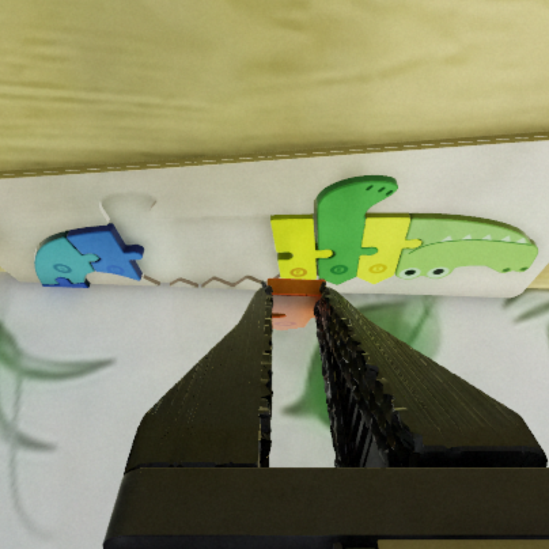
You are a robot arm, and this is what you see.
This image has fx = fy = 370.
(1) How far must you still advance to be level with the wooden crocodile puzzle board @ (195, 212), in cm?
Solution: 5.9
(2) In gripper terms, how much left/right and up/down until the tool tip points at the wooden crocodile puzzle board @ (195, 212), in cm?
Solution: 4.5 to the left / 0.5 up
